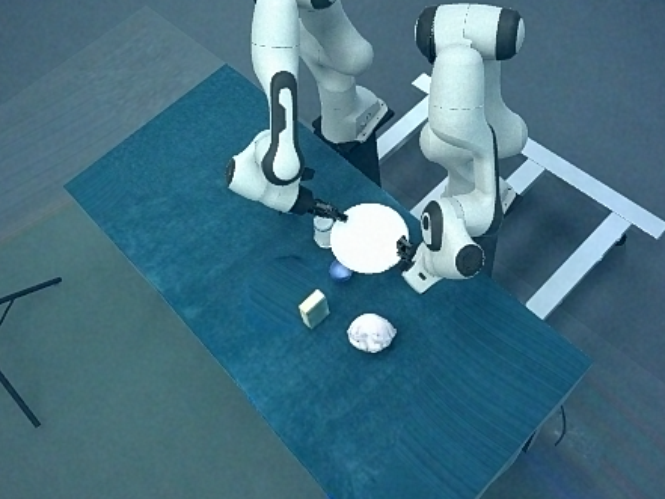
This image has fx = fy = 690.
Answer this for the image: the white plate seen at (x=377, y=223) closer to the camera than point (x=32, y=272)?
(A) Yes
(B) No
A
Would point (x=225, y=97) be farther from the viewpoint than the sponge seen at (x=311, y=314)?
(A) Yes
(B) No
A
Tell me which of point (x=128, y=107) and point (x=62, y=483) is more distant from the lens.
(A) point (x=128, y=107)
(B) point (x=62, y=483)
A
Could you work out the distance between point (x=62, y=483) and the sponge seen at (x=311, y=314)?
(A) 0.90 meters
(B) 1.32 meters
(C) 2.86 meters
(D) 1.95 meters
B
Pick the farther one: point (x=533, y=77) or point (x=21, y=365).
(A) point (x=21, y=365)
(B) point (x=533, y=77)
B
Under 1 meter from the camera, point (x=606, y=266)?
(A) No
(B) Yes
A
